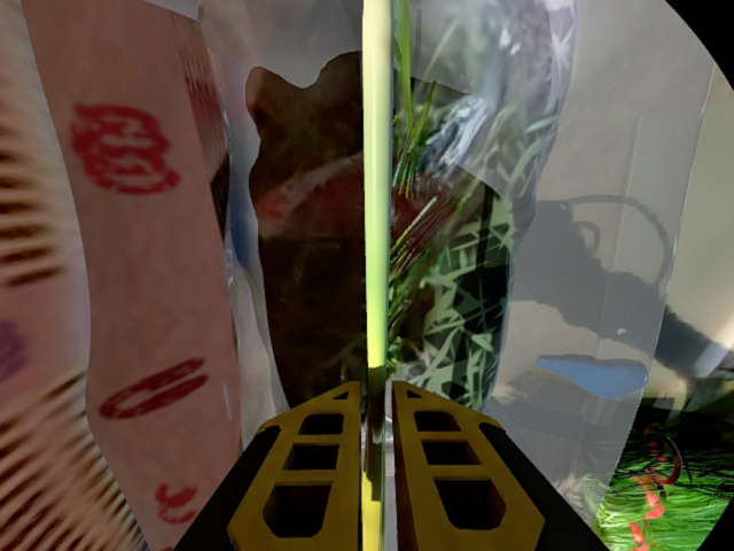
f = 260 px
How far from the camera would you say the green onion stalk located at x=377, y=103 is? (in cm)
5.8 centimetres
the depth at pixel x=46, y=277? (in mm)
132 millimetres
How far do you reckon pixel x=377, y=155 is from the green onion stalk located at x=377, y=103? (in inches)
0.4 inches
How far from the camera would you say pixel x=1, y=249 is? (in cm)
11.6 centimetres
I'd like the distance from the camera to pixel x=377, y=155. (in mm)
61 millimetres
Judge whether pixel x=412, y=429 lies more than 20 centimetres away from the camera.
no
